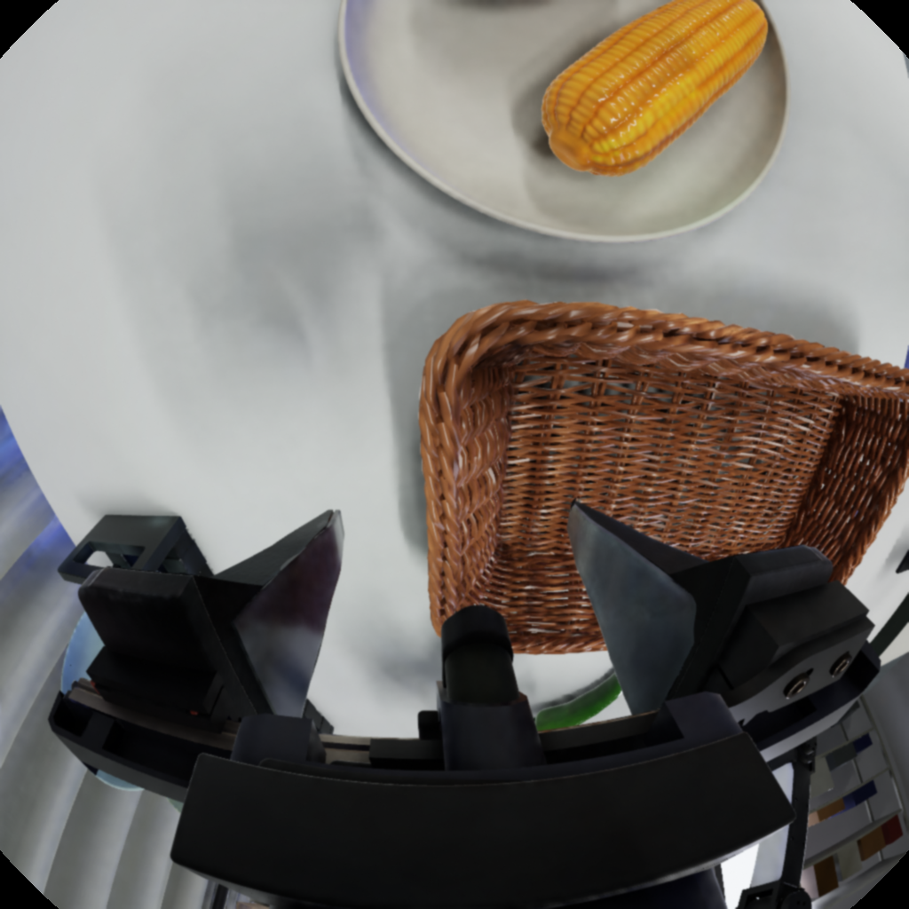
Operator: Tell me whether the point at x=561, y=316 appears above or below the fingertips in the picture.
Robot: Above.
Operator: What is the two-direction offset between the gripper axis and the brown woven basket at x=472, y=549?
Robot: Right 1.0cm, down 4.9cm.
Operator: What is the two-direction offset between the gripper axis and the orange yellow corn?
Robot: Right 7.4cm, up 15.9cm.
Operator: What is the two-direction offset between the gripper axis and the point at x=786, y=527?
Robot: Right 24.1cm, down 6.4cm.
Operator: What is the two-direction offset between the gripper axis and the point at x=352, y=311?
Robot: Left 4.7cm, up 6.4cm.
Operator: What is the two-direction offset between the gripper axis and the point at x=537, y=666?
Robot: Right 8.1cm, down 23.8cm.
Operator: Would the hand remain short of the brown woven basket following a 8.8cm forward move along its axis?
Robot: No.
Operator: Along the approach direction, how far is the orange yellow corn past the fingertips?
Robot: 0.8cm.
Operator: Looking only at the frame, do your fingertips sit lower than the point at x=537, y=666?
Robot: No.
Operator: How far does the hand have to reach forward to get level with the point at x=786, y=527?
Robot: 6.9cm.
